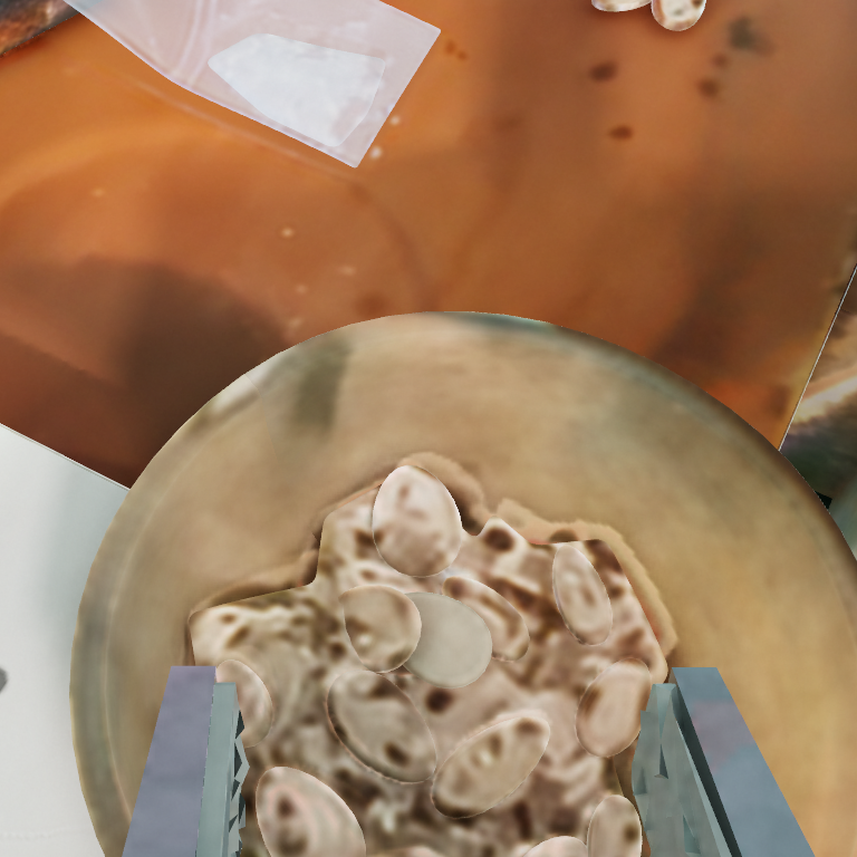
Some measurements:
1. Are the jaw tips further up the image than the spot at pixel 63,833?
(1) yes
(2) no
1
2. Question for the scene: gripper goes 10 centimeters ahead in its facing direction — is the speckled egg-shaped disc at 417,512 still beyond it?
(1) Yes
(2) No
2
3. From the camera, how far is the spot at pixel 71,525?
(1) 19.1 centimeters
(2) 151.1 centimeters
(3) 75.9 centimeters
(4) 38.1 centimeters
1
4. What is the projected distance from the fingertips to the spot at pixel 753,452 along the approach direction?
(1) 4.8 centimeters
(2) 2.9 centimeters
1
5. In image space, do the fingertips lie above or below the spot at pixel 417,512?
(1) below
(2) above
1
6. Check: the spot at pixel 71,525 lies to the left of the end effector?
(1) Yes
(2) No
1
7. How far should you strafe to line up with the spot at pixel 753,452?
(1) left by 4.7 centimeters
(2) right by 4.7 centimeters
2
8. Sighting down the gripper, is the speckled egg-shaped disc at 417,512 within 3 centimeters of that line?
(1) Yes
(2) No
1
